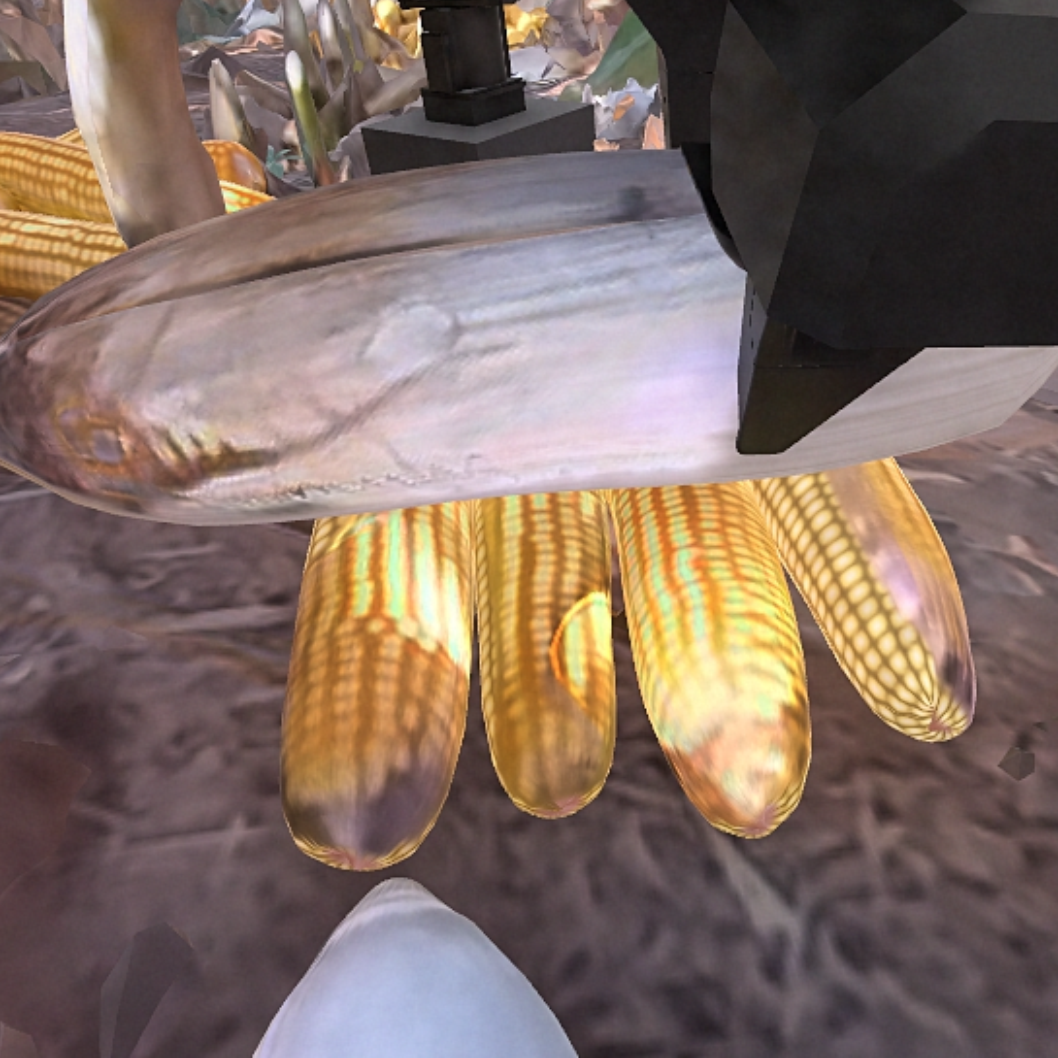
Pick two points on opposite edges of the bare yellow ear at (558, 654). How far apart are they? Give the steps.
Actual size ≈ 3.9 cm
Edge pixels: (479, 657), (613, 652)
Apparent size = sqrt((613 - 479)^2 + (657 - 652)^2) = 134 px
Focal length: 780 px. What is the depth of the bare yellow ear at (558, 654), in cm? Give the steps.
Distance from the camera = focal length * actual size / apparent size = 780 * 3.9 / 134 = 22.7 cm
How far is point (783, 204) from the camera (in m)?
0.073
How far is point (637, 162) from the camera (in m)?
0.167
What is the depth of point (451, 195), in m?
0.159
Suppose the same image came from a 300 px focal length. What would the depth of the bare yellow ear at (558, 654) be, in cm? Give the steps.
Distance from the camera = focal length * actual size / apparent size = 300 * 3.9 / 134 = 8.7 cm
